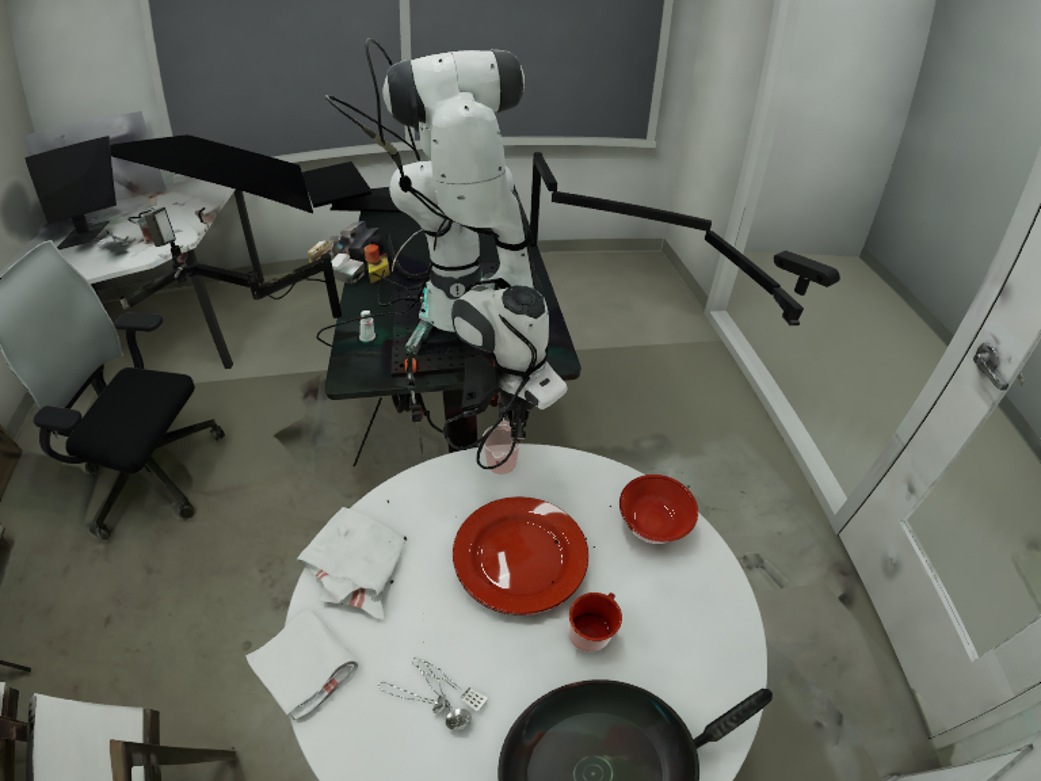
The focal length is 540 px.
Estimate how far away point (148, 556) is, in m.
1.685
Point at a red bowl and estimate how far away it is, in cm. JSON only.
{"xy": [667, 501], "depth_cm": 111.1}
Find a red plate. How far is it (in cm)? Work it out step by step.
Pixel: (518, 559)
Opposite edges: (452, 555), (587, 555)
Span in pixels = 587 − 452 = 135 px
Real span ≈ 25.7 cm
Depth = focal length × real span / span in pixels = 540 × 25.7 / 135 = 102.8 cm
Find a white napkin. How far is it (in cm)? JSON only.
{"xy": [311, 643], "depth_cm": 83.6}
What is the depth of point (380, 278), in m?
1.506
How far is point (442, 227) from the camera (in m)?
1.077
